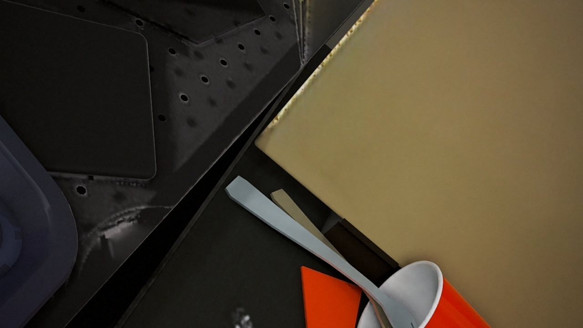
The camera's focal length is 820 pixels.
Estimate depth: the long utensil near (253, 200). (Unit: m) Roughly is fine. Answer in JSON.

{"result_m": 0.56}

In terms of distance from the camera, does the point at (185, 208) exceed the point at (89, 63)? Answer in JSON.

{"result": true}

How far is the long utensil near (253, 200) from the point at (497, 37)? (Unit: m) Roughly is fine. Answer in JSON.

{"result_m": 0.20}

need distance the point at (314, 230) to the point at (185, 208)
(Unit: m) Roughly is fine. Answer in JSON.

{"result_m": 0.28}

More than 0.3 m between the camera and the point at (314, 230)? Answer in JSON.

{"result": true}

